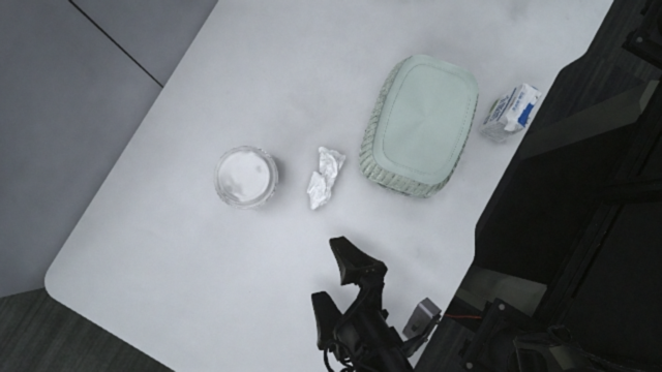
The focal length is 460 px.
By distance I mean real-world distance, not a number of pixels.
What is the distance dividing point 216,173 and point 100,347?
44.51 inches

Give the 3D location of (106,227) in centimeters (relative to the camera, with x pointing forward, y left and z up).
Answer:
(75.9, 37.4, -7.0)

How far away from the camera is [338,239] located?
0.559 metres

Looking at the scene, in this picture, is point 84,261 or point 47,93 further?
point 84,261

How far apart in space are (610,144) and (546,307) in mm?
356

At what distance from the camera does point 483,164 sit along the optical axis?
2.545 ft

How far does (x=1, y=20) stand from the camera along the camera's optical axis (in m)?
0.428

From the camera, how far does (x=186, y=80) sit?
782 millimetres

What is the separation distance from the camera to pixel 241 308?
0.750m

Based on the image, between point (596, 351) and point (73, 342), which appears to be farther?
point (73, 342)

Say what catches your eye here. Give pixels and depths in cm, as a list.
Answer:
- white cup [239, 180]: 63.8 cm
- crumpled white tissue [330, 163]: 74.7 cm
- green basket [437, 93]: 67.8 cm

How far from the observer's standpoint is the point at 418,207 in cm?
76.8

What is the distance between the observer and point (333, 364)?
2.440 ft

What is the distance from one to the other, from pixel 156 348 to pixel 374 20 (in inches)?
26.10

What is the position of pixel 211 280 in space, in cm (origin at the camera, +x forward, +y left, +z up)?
(75.3, 19.7, -15.6)

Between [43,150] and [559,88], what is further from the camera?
[559,88]

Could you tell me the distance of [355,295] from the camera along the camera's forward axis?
754mm

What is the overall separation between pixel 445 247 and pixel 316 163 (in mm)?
258
